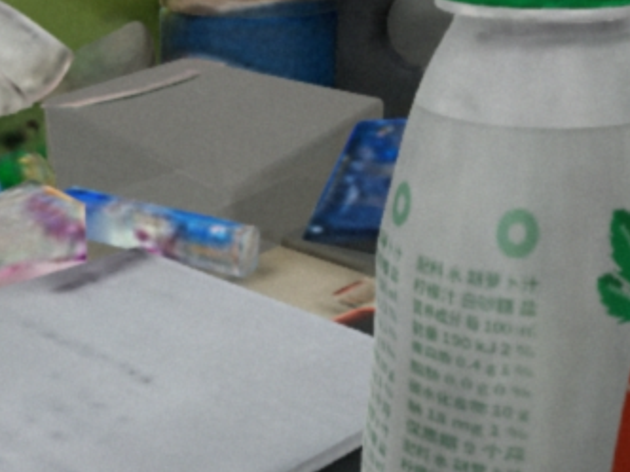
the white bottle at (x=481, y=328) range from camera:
206 mm
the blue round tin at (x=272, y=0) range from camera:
727 mm
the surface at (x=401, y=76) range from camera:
691 mm
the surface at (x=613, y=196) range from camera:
201 mm
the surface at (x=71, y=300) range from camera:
513 mm
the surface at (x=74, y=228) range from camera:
565 mm
